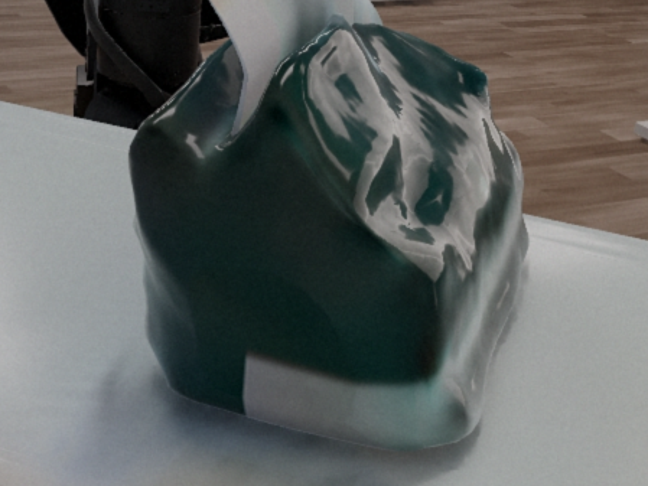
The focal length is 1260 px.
Query: what is distance of the green tissue pack near 374,222 to the camera
Roughly is fine. Reply in plain English.
Result: It's 31 cm away.
Query: what is distance of the spot at 243,459 to the camera
Roughly is fine. Reply in plain English.
Result: It's 32 cm away.
Query: what is distance of the spot at 459,367 to the camera
Roughly is fine. Reply in plain English.
Result: It's 34 cm away.
